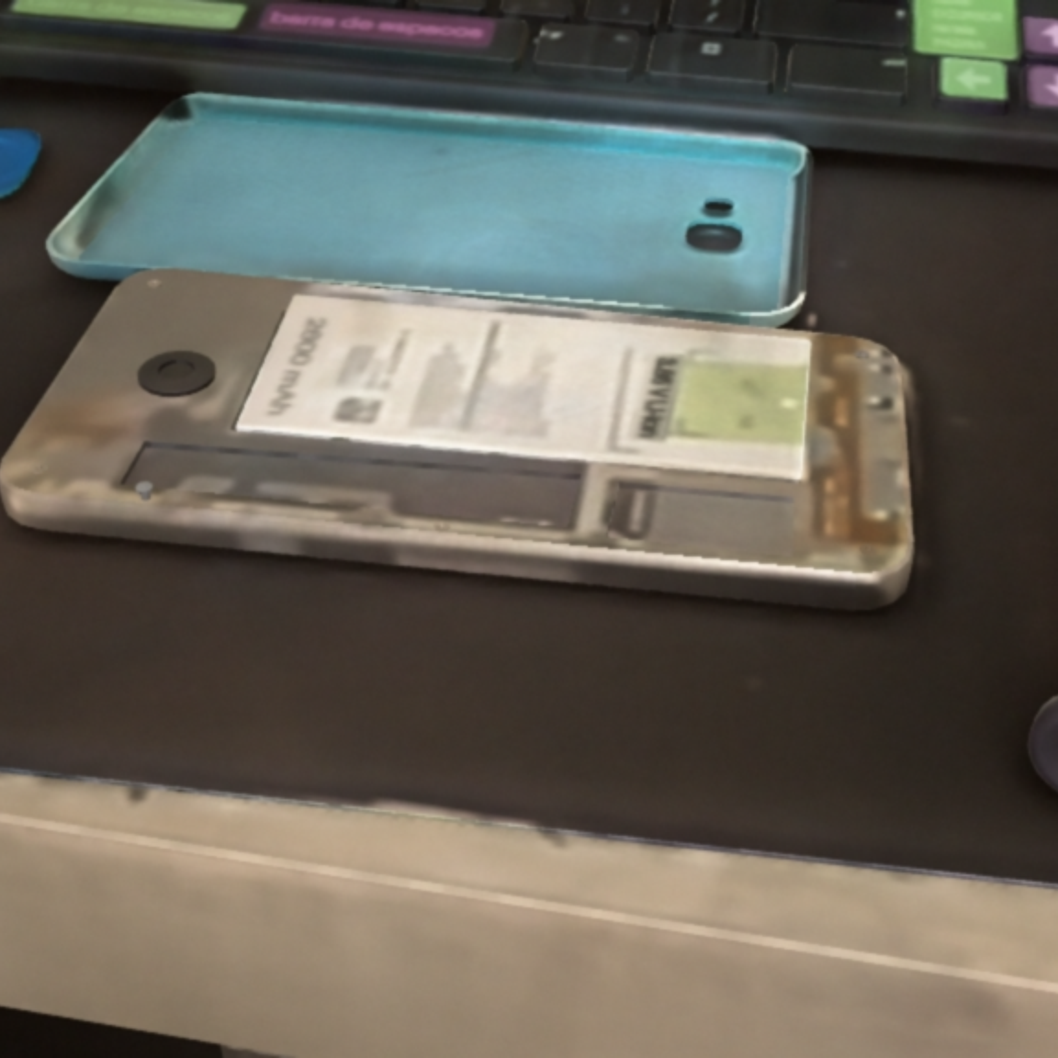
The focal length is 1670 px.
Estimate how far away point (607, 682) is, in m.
0.241
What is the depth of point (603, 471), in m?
0.266
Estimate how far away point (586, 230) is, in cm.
33.9
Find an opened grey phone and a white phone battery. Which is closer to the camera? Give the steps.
Opened grey phone: pixel (208, 478), depth ~ 26.2 cm
White phone battery: pixel (461, 355), depth ~ 29.0 cm
Comparison: 26.2 < 29.0
Answer: opened grey phone
